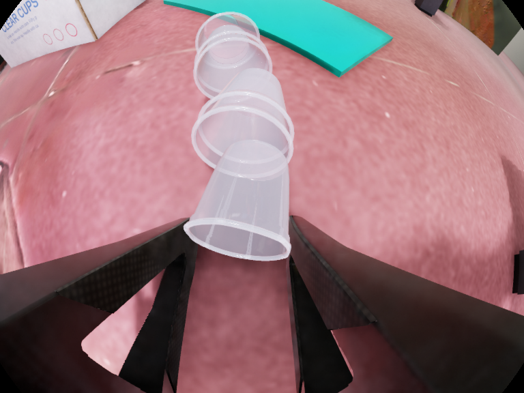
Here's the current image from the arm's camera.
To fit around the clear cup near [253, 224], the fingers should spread 29 mm.
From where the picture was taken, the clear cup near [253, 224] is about 57 mm away.
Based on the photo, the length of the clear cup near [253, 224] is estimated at 46 mm.
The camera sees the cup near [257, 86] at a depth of 76 mm.
